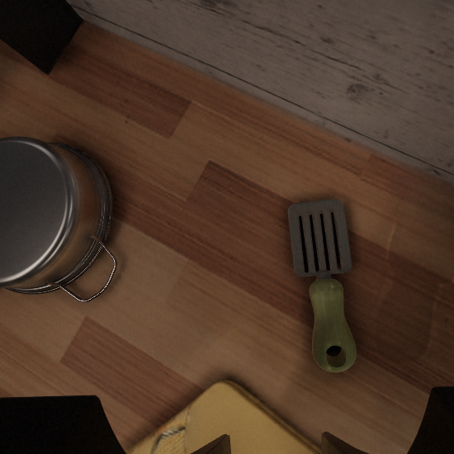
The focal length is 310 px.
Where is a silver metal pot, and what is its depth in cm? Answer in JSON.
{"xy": [30, 191], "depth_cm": 17.4}
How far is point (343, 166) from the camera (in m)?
0.19
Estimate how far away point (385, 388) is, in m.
0.17
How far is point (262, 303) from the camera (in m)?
0.18
